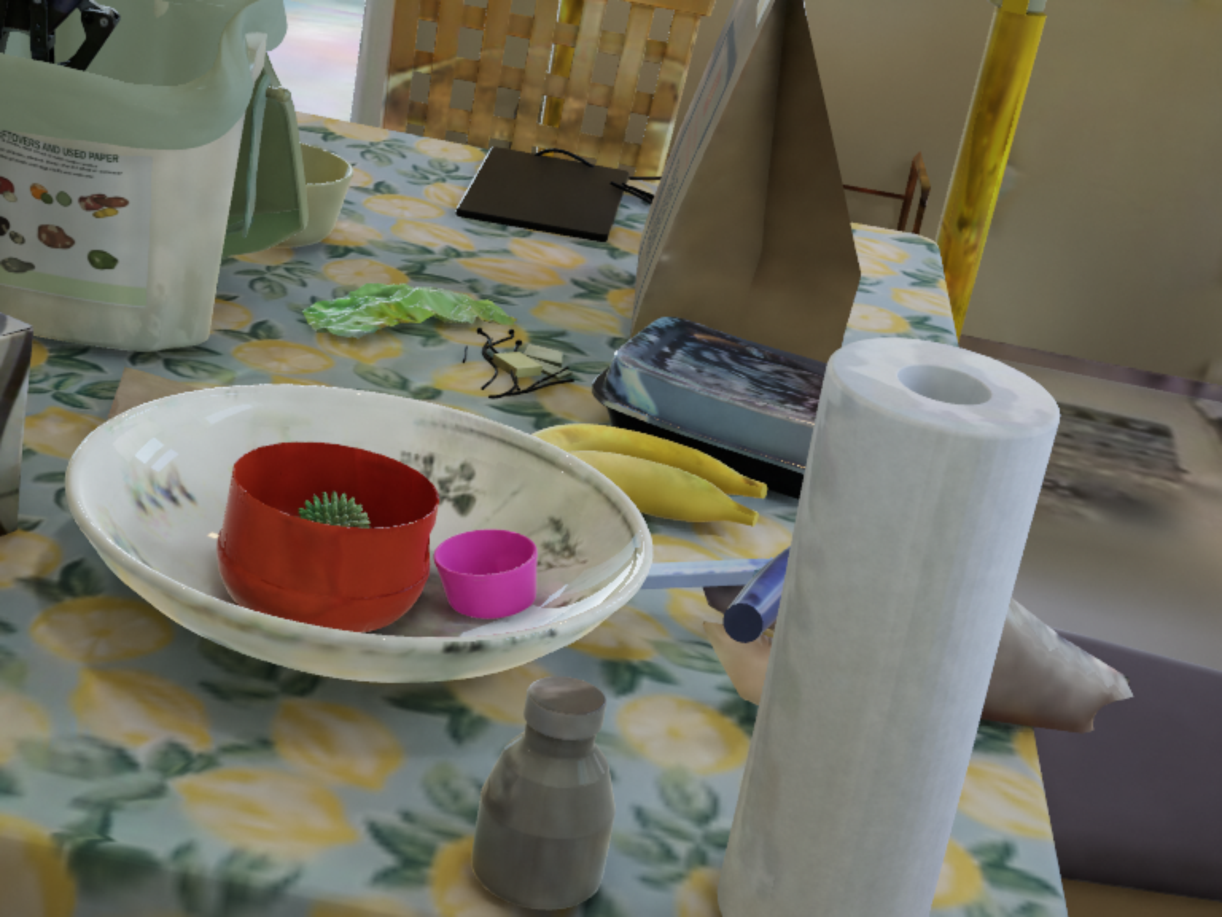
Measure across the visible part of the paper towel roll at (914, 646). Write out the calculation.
True size ≈ 9.7 cm
Edges: (776, 618), (994, 663)
Size in pixels = √((994 − 776)² + (663 − 618)²) = 223 px
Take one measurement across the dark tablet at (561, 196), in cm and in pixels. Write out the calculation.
True size ≈ 14.9 cm
Edges: (472, 181), (618, 206)
Size in pixels = √((618 − 472)² + (206 − 181)²) = 148 px
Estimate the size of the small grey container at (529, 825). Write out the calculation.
True size ≈ 8.2 cm
Edges: (531, 907), (558, 738)
Size in pixels = √((558 − 531)² + (907 − 738)²) = 171 px
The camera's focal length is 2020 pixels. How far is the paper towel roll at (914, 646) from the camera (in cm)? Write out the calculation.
Depth = focal length × true size / size in pixels = 2020 × 9.7 / 223 = 87.9 cm
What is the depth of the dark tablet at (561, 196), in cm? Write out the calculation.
Depth = focal length × true size / size in pixels = 2020 × 14.9 / 148 = 203.4 cm
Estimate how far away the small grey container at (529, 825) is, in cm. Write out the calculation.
Depth = focal length × true size / size in pixels = 2020 × 8.2 / 171 = 96.9 cm
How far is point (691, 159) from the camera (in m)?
1.604
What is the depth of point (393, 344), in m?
1.583
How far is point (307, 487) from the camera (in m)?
1.201
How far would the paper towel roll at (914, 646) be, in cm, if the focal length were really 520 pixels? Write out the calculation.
Depth = focal length × true size / size in pixels = 520 × 9.7 / 223 = 22.6 cm
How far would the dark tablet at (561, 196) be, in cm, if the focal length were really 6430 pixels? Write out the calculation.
Depth = focal length × true size / size in pixels = 6430 × 14.9 / 148 = 647.3 cm
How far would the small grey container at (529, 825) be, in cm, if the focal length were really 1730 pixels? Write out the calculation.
Depth = focal length × true size / size in pixels = 1730 × 8.2 / 171 = 83.0 cm
